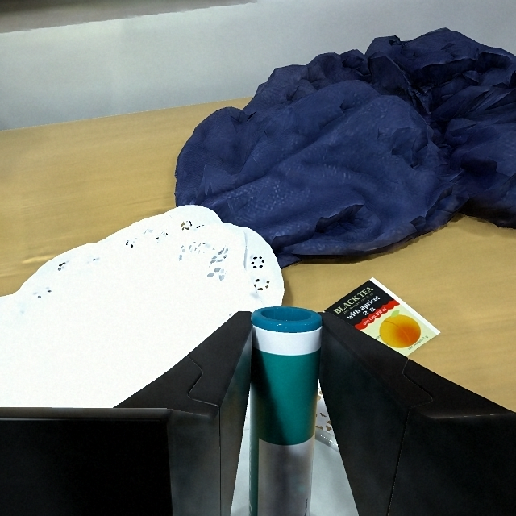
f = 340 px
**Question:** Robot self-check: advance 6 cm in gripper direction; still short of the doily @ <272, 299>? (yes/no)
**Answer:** yes

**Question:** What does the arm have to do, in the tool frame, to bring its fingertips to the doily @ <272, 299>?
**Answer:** right: 0.6 cm, then down: 5.4 cm, then forward: 13.6 cm

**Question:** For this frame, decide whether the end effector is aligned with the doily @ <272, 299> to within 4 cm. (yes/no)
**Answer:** no

